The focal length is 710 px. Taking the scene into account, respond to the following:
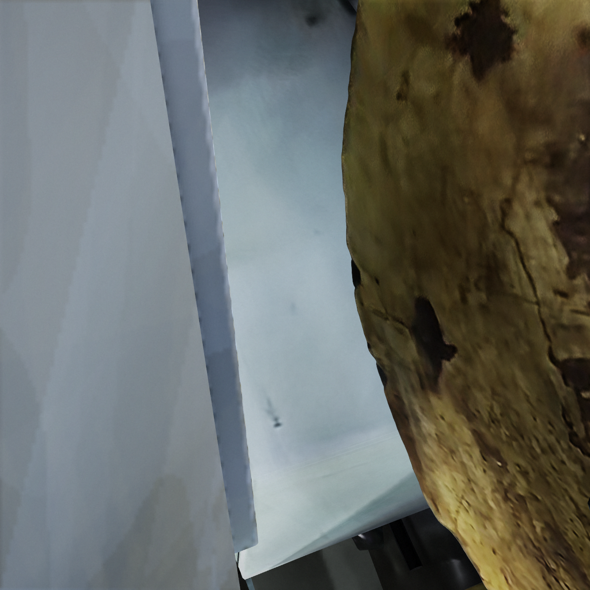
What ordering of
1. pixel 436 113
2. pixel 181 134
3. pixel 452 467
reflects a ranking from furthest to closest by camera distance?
pixel 452 467 → pixel 436 113 → pixel 181 134

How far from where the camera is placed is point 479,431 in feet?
1.48

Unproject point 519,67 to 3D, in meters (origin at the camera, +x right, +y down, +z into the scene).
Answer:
(0.111, -0.112, 0.348)

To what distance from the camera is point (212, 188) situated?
0.322 feet

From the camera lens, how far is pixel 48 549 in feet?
0.14

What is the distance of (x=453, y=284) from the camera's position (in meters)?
0.44

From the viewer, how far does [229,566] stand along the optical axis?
8.2cm

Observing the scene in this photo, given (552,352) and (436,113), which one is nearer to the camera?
(552,352)

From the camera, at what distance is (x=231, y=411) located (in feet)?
0.41

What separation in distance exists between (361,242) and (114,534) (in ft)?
1.66

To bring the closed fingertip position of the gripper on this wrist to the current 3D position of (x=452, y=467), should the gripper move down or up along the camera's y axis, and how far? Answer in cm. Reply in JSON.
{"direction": "down", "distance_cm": 10.6}

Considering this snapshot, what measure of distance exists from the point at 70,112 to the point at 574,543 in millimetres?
413

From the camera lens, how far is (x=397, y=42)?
0.44 metres

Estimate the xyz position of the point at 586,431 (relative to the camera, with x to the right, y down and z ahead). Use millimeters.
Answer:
(147, 69, 356)

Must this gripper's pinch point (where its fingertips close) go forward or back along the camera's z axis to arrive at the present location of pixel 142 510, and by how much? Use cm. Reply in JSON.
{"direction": "back", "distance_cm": 3.1}

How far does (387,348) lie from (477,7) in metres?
0.27

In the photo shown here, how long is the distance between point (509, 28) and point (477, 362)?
19.4 centimetres

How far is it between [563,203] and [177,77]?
29.2 cm

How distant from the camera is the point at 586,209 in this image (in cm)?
32.7

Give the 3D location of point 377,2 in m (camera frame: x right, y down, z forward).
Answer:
(0.053, -0.187, 0.454)

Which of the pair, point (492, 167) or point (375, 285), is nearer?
point (492, 167)

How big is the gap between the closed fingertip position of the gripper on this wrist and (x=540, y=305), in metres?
0.32

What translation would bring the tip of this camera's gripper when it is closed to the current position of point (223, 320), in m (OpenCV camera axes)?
(-0.003, -0.011, 0.025)

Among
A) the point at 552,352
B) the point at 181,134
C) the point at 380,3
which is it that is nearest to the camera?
the point at 181,134

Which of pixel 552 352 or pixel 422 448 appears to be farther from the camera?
pixel 422 448

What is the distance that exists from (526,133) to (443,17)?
90mm

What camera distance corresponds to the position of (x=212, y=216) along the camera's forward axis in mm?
101
